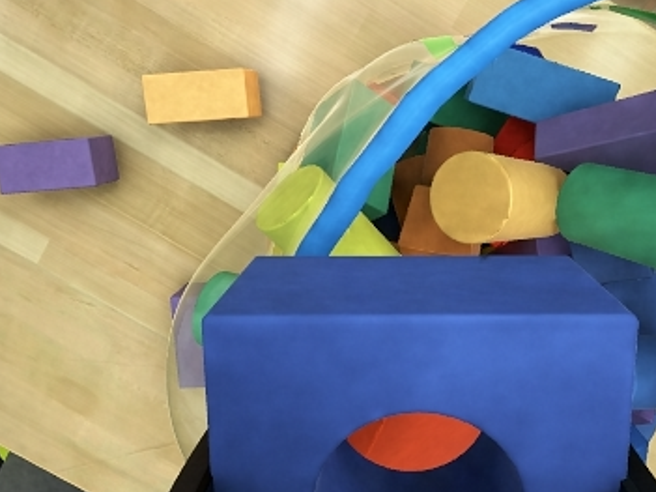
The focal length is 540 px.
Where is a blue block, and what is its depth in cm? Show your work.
Position in the image: (436, 345)
Edge pixels: (209, 446), (629, 446)
Size in the image = 629 - 209 = 420 px
True size ≈ 7.4 cm
Depth = focal length · true size / size in the image = 540 · 7.4 / 420 = 9.5 cm
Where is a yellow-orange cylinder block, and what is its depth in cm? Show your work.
Position in the image: (503, 212)
Edge pixels: (498, 155), (498, 241)
Size in the image = 241 - 155 = 86 px
True size ≈ 3.5 cm
Depth = focal length · true size / size in the image = 540 · 3.5 / 86 = 22.0 cm
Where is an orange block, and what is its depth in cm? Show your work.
Position in the image: (240, 98)
Edge pixels: (143, 99), (259, 91)
Size in the image = √((259 - 143)² + (99 - 91)²) = 116 px
True size ≈ 8.3 cm
Depth = focal length · true size / size in the image = 540 · 8.3 / 116 = 38.6 cm
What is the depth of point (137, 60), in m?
0.431
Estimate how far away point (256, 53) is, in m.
0.428
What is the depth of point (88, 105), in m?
0.437
